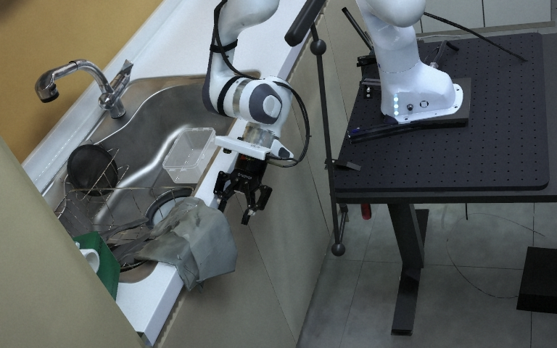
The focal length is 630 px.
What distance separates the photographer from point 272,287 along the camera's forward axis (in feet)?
6.267

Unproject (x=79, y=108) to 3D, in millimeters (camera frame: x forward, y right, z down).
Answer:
(1986, -625, -206)

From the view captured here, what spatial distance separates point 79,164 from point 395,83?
36.78 inches

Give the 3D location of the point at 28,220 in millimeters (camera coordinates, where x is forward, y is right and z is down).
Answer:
(1002, -396, 74)

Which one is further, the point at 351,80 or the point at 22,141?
the point at 351,80

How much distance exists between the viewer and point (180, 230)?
1461 millimetres

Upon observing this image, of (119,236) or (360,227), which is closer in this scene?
(119,236)

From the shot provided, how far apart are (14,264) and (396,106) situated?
106.3 centimetres

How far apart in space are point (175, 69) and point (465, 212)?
119.2 cm

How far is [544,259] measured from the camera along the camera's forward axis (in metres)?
2.052

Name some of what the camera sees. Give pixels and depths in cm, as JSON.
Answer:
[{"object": "silver faucet lever handle", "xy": [125, 69], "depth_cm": 199.6}, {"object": "grey cloth", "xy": [219, 259], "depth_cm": 147.2}]

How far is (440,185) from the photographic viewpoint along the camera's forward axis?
1.521m

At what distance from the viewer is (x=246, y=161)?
1487mm

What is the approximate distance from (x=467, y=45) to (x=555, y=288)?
2.629ft

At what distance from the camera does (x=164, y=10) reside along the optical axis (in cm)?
242.8

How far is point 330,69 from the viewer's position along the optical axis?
2.402 metres

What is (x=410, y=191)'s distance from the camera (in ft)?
5.085

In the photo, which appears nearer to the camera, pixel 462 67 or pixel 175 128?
pixel 462 67
